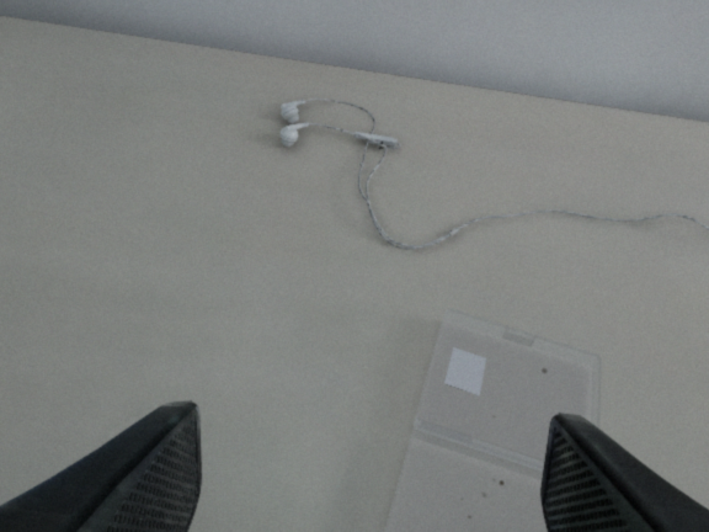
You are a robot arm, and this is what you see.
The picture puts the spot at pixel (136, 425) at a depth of 4.1 in.
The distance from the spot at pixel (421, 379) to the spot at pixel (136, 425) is 11.2 in.
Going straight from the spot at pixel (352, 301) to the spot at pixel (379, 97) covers 10.8 in.
